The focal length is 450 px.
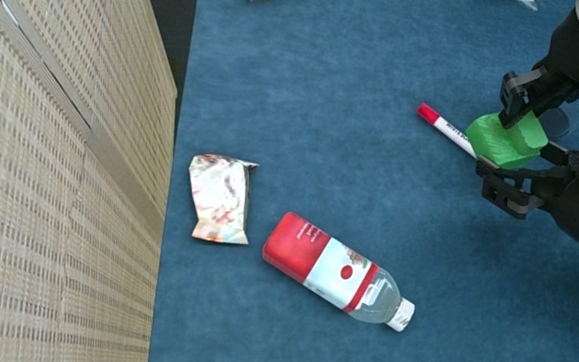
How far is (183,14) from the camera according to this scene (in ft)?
5.354

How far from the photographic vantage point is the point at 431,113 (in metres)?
0.657

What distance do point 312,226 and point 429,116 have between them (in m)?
0.264

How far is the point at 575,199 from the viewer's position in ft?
1.314

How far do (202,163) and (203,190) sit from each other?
0.128 feet

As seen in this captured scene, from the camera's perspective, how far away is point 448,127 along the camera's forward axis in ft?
2.135

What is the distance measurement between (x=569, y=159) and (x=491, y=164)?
3.38 inches

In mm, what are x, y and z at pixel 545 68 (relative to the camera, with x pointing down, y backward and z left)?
(-108, -418, -247)

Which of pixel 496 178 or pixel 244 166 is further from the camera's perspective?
pixel 244 166

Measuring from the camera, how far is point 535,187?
446 millimetres

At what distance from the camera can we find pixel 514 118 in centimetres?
49.9

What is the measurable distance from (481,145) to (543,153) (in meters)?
0.078

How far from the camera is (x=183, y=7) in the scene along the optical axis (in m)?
1.643

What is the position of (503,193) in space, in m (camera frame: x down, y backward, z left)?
(0.013, -0.446, -0.220)

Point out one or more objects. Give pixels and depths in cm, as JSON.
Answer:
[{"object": "plastic bottle", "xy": [315, 271], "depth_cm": 51.4}]

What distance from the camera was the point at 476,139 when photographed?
54.2 cm

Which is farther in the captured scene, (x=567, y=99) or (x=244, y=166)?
(x=244, y=166)

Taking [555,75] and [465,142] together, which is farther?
[465,142]
